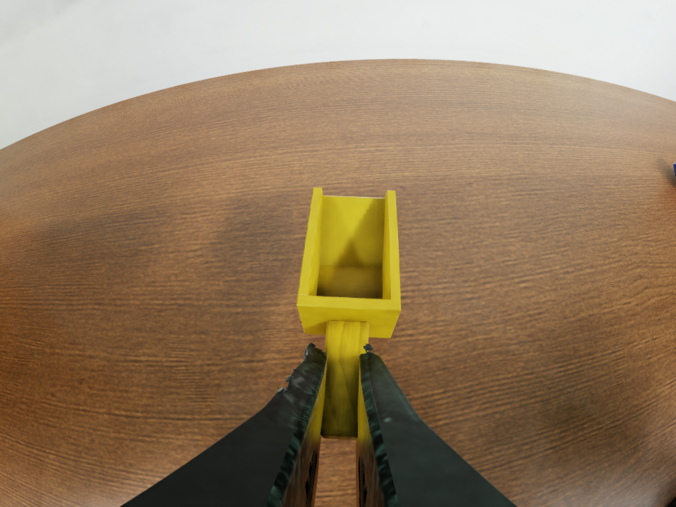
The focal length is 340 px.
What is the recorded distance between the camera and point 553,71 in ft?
0.91

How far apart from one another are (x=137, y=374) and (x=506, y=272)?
20.5cm

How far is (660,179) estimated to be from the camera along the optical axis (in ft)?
0.68

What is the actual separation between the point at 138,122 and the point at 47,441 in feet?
0.84

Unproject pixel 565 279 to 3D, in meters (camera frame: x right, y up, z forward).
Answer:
(0.132, -0.015, 0.167)

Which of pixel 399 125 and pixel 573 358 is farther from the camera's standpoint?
pixel 399 125

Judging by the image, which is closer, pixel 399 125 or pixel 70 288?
pixel 70 288

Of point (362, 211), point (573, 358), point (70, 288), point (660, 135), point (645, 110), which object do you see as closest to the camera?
point (362, 211)

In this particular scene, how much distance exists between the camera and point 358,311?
9.1 cm

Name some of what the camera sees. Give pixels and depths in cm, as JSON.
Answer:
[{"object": "yellow scoop", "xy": [365, 236], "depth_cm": 11.8}]

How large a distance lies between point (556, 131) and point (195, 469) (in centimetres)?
30.5

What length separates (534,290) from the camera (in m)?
0.17

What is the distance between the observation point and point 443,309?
0.16 metres

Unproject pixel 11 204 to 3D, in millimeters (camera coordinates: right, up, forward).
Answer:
(-312, 46, 217)

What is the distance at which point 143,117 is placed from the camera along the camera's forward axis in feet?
0.83

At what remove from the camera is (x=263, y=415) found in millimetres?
57

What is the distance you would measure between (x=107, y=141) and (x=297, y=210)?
199mm

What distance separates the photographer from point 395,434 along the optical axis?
0.05 metres
